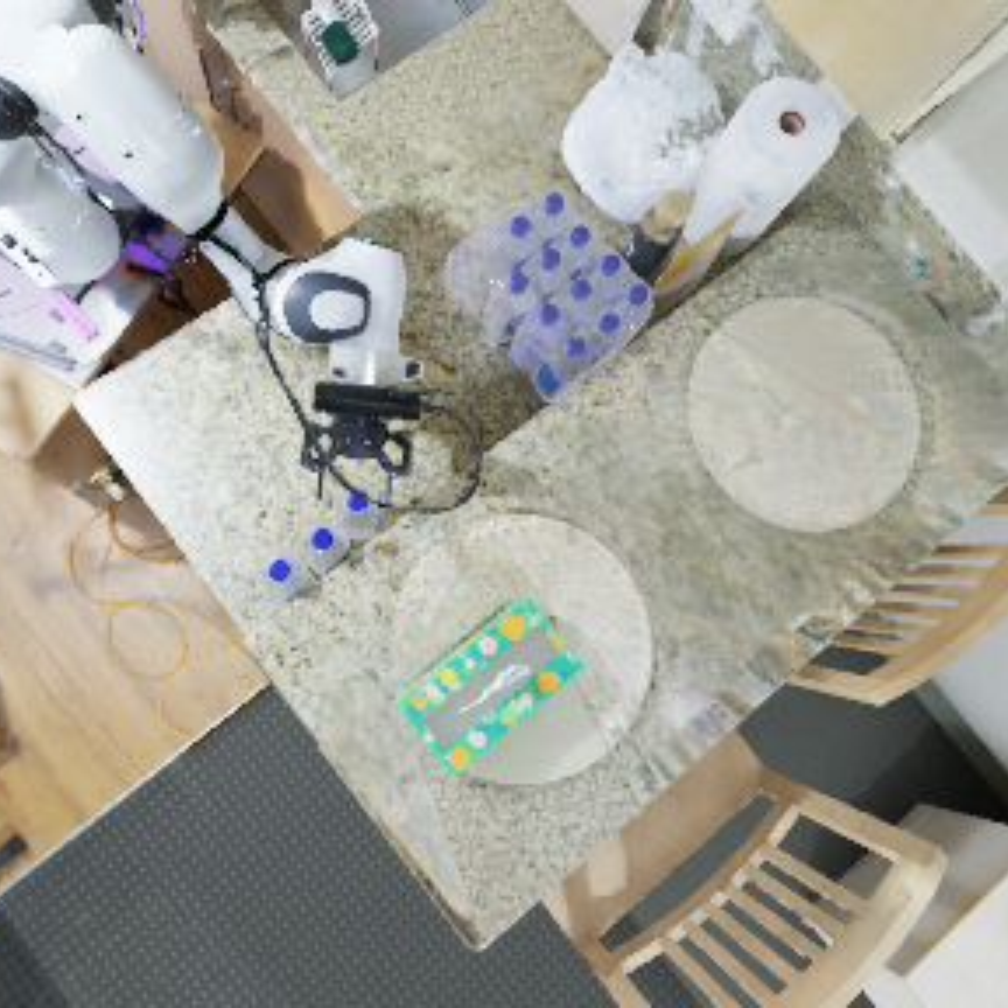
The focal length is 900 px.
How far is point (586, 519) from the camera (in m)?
1.331
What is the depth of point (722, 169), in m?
1.365
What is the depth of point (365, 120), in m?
1.533
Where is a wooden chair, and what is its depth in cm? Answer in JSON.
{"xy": [743, 778], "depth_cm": 163.4}
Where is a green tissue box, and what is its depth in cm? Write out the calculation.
Pixel: (533, 687)
Opposite edges: (424, 738), (556, 631)
Size in the image = sqrt((556 - 424)^2 + (738 - 631)^2) = 170 px
Real size ≈ 22.4 cm
Depth = focal length * real size / size in the image = 900 * 22.4 / 170 = 118.6 cm
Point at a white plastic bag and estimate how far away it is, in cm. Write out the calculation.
Pixel: (673, 124)
Opposite edges: (589, 91), (710, 153)
Size in the image = sqrt((710 - 589)^2 + (153 - 91)^2) = 136 px
Real size ≈ 21.5 cm
Depth = focal length * real size / size in the image = 900 * 21.5 / 136 = 142.3 cm
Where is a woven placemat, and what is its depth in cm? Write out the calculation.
Pixel: (792, 376)
Opposite edges: (803, 298), (803, 531)
Size in the image = 531 - 298 = 233 px
Real size ≈ 37.2 cm
Depth = focal length * real size / size in the image = 900 * 37.2 / 233 = 143.7 cm
